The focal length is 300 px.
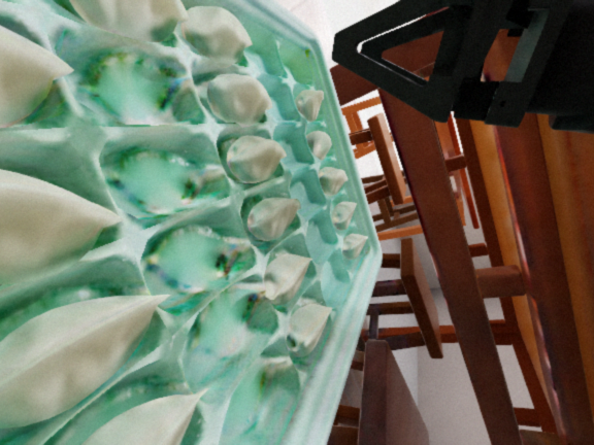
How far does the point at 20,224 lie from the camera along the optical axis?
0.188ft

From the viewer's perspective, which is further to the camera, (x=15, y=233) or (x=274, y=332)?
(x=274, y=332)

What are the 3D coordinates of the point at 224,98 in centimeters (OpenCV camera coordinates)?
(-3.7, -6.2, 14.8)

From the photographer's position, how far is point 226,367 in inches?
5.01

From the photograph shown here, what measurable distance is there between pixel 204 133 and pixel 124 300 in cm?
8.4

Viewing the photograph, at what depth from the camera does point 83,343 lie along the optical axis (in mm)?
63

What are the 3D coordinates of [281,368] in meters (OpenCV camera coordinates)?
(-0.010, 0.077, 0.159)

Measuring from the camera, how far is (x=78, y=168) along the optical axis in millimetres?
84

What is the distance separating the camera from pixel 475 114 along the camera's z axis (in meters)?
0.181

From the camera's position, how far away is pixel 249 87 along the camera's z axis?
15.8 centimetres

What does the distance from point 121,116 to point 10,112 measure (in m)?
0.049

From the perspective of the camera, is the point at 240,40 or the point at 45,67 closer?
the point at 45,67

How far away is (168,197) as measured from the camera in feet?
0.407

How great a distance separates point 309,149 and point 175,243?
0.161m

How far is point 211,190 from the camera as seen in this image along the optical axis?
13.9 cm

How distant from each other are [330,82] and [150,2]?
0.212 m

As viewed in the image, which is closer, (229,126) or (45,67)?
(45,67)
